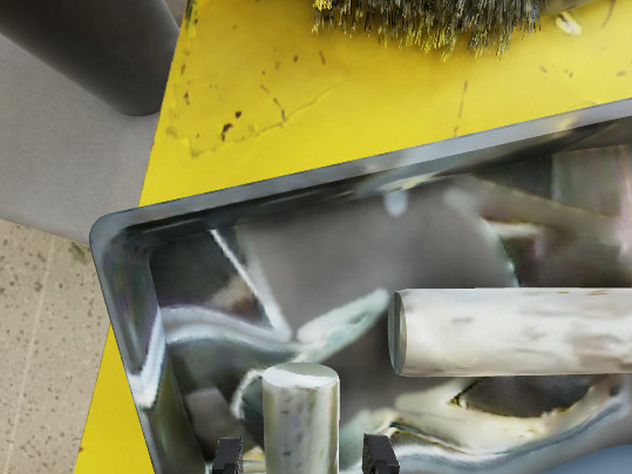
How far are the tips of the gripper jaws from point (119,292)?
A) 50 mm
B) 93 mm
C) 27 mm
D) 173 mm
B) 93 mm
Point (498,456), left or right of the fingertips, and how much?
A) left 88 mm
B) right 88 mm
B) right 88 mm
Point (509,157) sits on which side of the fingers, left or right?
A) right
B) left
A) right
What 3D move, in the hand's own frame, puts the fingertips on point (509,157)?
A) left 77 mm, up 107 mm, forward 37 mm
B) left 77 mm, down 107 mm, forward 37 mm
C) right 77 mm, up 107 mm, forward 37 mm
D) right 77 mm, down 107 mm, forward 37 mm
C) right 77 mm, up 107 mm, forward 37 mm
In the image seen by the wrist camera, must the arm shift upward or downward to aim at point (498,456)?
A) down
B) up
A) down
